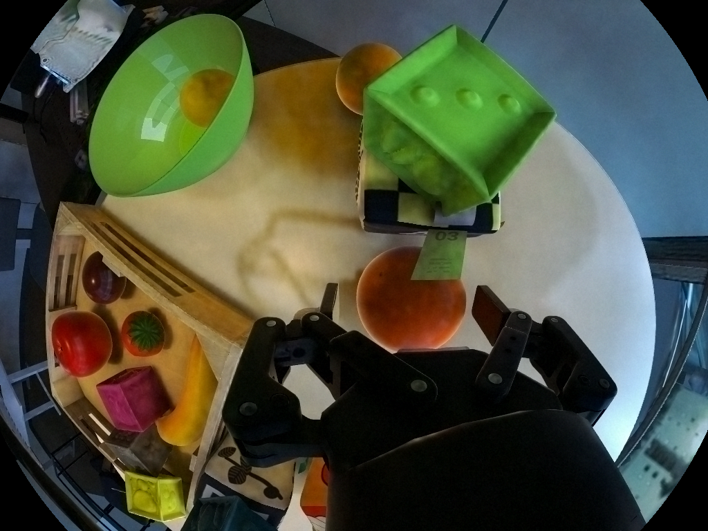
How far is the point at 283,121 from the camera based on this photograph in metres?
0.20

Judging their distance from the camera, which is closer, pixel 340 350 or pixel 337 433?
pixel 337 433

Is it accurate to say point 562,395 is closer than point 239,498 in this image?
Yes

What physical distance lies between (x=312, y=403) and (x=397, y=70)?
243 mm

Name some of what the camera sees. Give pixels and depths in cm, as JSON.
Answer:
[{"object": "strawberry", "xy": [147, 343], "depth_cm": 18.3}, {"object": "red apple", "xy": [84, 341], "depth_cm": 16.5}, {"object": "green bowl", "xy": [165, 154], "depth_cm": 19.8}, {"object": "checkered cube", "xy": [396, 205], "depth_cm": 12.6}, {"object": "pink block", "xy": [126, 390], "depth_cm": 17.2}, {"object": "green block", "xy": [490, 121], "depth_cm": 7.4}]

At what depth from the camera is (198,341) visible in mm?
184

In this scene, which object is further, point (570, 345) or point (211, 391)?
point (211, 391)

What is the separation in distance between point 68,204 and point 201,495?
0.32 meters

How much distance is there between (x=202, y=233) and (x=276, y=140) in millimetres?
104

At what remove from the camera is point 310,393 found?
21.7 cm

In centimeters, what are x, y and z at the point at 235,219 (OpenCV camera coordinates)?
(-10.0, -3.9, 21.0)

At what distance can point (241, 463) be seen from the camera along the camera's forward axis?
172 millimetres

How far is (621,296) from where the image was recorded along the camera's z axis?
20.0 centimetres

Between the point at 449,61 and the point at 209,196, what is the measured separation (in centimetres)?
21.2

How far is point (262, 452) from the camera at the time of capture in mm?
66

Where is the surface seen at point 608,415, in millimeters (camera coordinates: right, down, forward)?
(352, 207, 209)

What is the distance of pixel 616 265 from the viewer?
199mm

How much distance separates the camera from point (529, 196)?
0.655 ft
